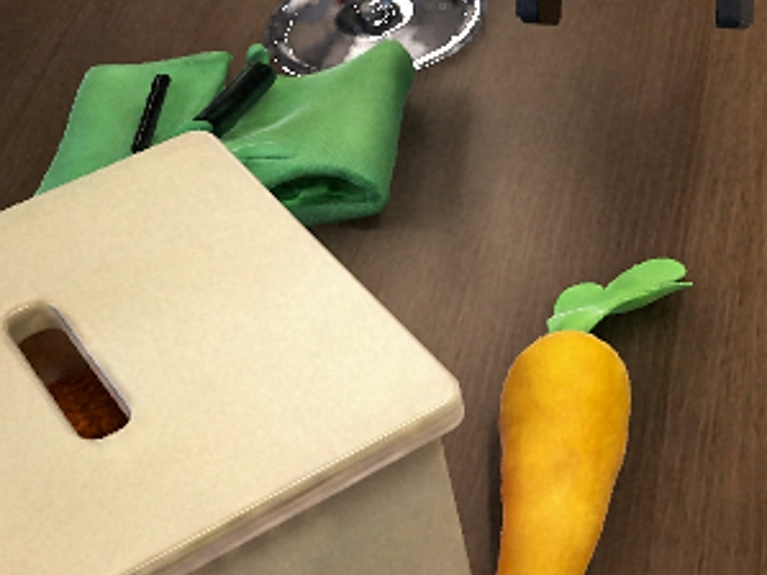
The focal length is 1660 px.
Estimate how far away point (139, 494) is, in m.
0.38
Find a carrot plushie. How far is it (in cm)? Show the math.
Position in the image: (573, 447)
Edges: (498, 422), (620, 467)
Size in the image = √((620 - 498)² + (467 - 422)²) = 130 px
True size ≈ 4.0 cm
Distance from the camera = focal length · true size / size in the image = 1660 · 4.0 / 130 = 51.1 cm
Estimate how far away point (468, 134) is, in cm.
66.5
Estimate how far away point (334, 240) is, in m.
0.62
